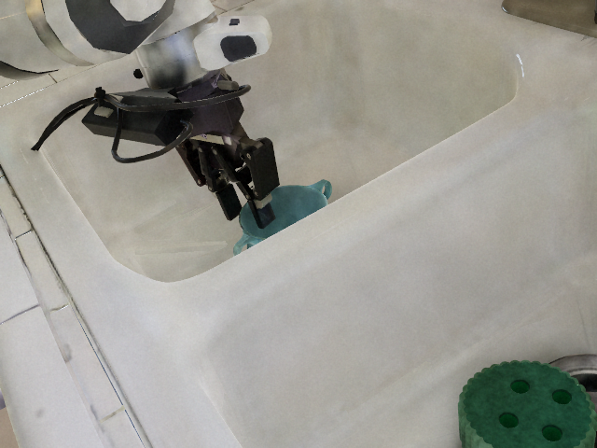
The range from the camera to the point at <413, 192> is 20.6 inches.
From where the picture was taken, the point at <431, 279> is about 22.2 inches away.
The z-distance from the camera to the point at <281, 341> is 19.8 inches.
